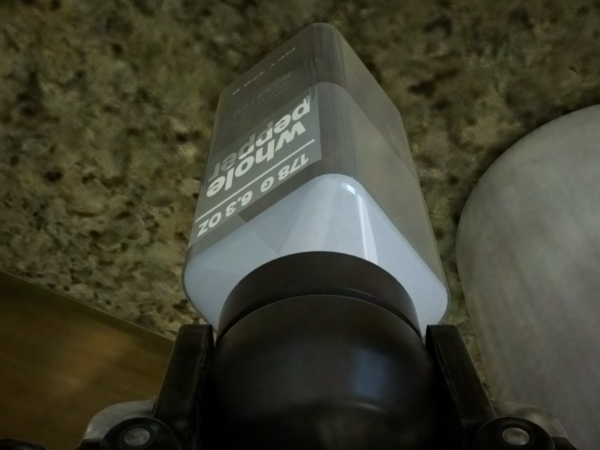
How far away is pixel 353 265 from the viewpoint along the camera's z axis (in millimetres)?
157

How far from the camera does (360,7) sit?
0.943 feet

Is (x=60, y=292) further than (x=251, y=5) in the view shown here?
Yes

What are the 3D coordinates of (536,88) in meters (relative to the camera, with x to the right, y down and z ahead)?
(0.099, -0.057, 0.306)

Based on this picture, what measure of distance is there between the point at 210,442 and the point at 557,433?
0.202 ft

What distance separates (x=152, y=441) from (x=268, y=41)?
8.29 inches

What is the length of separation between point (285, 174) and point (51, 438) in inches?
17.75

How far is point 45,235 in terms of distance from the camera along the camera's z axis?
0.35 meters

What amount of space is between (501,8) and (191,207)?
15.9cm

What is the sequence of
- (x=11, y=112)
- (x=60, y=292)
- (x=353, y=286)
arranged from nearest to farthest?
(x=353, y=286) → (x=11, y=112) → (x=60, y=292)

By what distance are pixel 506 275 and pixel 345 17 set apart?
0.387 feet

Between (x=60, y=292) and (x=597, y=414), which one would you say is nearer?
(x=597, y=414)

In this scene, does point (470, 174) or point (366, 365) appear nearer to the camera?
point (366, 365)

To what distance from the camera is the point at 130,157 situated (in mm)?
325

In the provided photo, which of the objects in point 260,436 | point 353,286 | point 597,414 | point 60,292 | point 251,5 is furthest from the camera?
point 60,292

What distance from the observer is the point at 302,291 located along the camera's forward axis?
0.15 metres

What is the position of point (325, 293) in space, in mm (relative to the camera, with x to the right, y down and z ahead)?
(5, 14, 149)

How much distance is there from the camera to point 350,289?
5.88 inches

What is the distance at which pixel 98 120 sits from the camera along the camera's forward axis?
12.41 inches

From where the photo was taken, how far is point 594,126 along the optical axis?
0.29m

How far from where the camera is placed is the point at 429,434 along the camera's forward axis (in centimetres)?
13.3

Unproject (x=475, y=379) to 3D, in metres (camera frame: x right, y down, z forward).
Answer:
(0.033, 0.029, 0.136)

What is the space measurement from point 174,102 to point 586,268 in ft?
0.58
